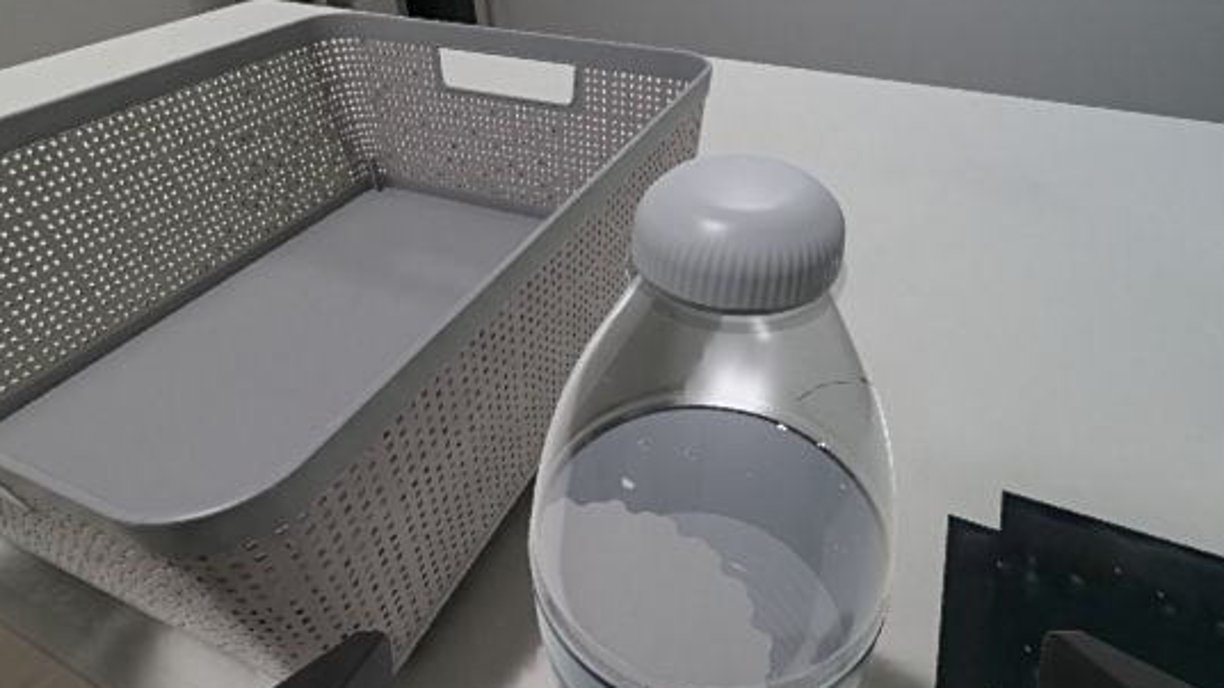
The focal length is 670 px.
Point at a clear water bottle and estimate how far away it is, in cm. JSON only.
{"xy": [656, 611], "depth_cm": 9.2}
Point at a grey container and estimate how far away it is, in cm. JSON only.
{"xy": [371, 453], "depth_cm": 17.9}
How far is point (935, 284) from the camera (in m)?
0.424
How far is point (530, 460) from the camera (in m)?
0.296
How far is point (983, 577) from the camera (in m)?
0.267
